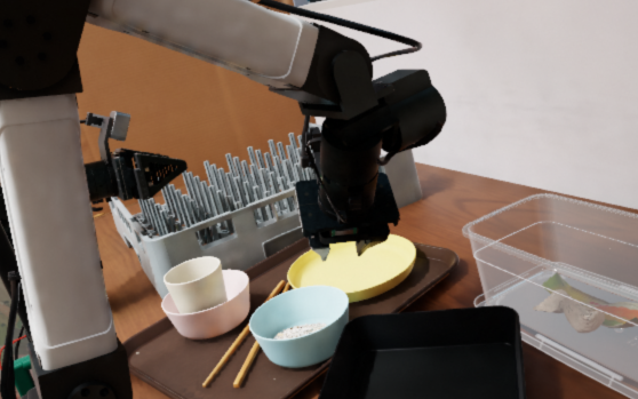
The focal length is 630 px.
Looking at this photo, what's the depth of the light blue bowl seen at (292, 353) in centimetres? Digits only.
68.7
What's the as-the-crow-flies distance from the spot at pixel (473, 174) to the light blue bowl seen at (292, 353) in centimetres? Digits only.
64.2
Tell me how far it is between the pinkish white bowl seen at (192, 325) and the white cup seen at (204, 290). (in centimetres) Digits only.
4.9
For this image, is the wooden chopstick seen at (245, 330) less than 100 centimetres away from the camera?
Yes.
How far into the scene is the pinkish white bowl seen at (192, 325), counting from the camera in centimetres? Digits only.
80.0
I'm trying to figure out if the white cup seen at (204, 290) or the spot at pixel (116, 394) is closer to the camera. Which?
spot at pixel (116, 394)
